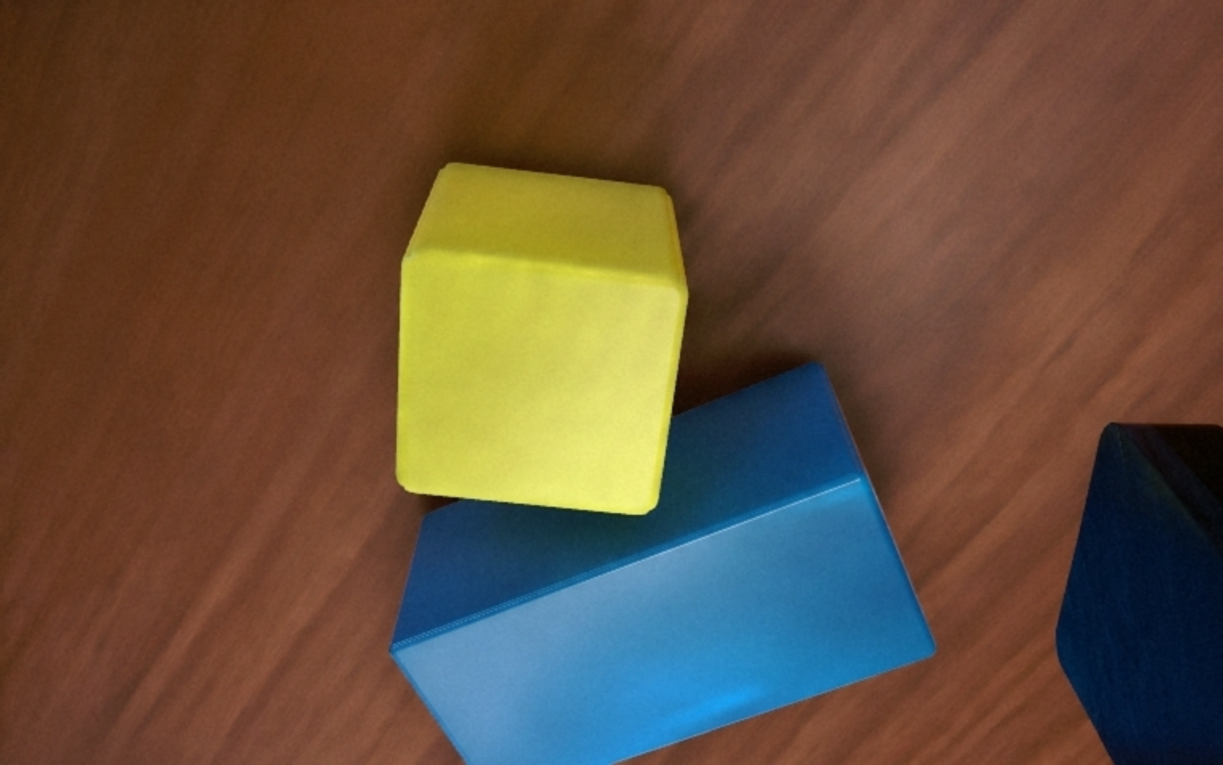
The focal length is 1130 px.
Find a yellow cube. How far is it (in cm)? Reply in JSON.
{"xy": [548, 368], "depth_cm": 11.6}
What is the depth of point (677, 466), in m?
0.141
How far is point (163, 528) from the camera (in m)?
0.161
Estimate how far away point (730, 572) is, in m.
0.129
